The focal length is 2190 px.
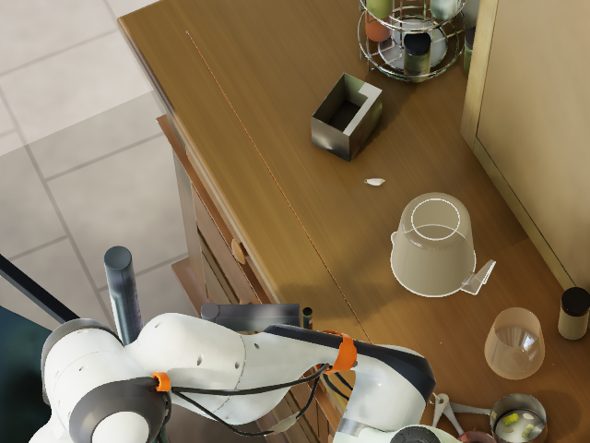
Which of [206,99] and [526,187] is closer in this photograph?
[526,187]

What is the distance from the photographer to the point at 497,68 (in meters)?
3.257

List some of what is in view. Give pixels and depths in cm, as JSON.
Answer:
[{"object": "translucent plastic container", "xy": [435, 267], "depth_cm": 327.6}, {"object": "open box", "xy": [348, 128], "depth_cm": 341.3}, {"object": "cylindrical jar", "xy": [574, 329], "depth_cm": 326.0}, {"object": "wire spice rack", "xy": [388, 49], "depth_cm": 357.7}, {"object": "steel measuring cups", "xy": [497, 414], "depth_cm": 321.8}, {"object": "clear stemless glass", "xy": [510, 352], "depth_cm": 317.2}]

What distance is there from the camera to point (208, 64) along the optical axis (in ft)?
11.752

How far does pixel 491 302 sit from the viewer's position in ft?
10.926

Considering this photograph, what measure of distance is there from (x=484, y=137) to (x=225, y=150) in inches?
16.32

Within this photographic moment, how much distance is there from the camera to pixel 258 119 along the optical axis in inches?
138.63

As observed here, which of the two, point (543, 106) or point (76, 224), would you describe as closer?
point (543, 106)

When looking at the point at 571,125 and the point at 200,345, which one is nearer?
the point at 200,345

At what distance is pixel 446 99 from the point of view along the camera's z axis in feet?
11.576

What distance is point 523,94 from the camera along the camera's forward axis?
320.4cm

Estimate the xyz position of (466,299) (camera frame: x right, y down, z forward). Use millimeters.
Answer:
(260, 119, 3334)

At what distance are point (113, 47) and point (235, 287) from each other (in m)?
0.990

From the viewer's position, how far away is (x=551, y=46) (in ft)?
9.994

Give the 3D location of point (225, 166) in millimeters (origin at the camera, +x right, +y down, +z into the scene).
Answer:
(-110, -87, 3476)

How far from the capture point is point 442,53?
3569mm

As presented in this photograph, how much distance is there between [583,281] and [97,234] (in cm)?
144.7

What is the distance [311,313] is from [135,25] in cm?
71.3
